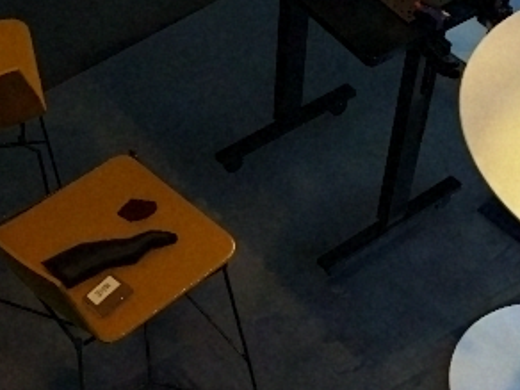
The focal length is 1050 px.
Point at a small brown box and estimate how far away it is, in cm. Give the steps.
Position in the image: (109, 289)
Edge pixels: (91, 309), (123, 281)
Span in pixels = √((123 − 91)² + (309 − 281)²) = 43 px
True span ≈ 9.4 cm
Depth = focal length × true span ÷ span in pixels = 1050 × 9.4 ÷ 43 = 229.5 cm
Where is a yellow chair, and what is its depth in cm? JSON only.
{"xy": [180, 260], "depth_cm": 229.1}
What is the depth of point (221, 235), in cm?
232.0
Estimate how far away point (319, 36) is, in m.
3.886
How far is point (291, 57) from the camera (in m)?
3.223
